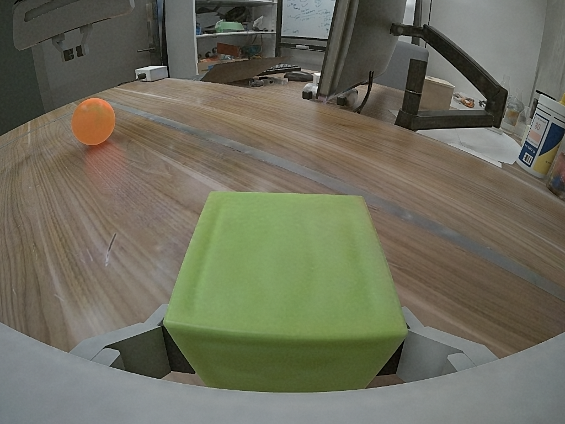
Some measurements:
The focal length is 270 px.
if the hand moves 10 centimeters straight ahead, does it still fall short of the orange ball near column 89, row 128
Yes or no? Yes.
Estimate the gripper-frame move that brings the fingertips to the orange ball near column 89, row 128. 11.5 inches left, 5.2 inches up, 9.7 inches forward.
